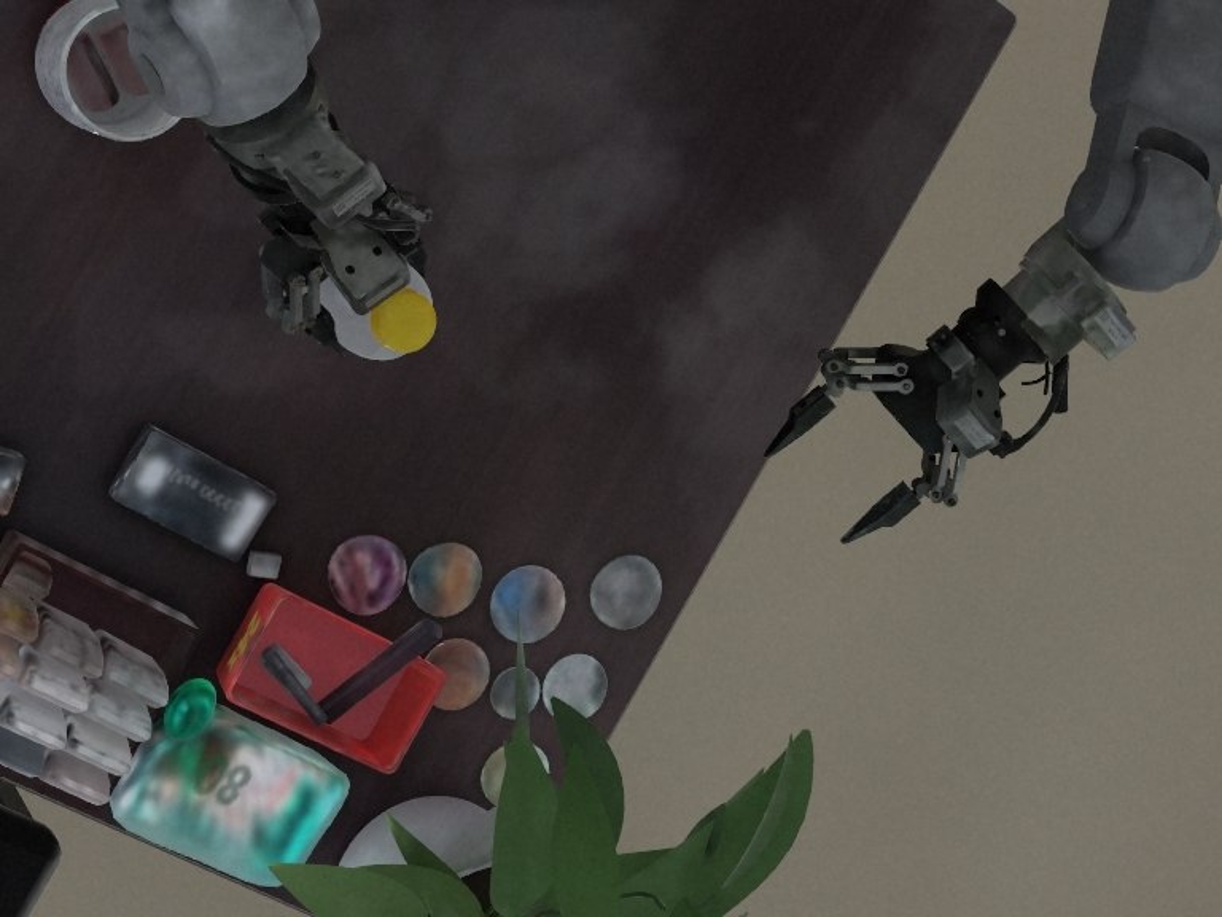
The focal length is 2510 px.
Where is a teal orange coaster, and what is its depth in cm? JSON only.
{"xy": [454, 572], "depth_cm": 187.6}
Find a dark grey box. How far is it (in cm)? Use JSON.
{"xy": [164, 472], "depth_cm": 175.1}
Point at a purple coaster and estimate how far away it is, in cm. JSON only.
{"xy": [365, 562], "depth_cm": 184.5}
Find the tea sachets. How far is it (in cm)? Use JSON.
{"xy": [132, 680], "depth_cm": 171.9}
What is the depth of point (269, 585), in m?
1.812
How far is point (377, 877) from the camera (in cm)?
166.3
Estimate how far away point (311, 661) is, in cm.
184.4
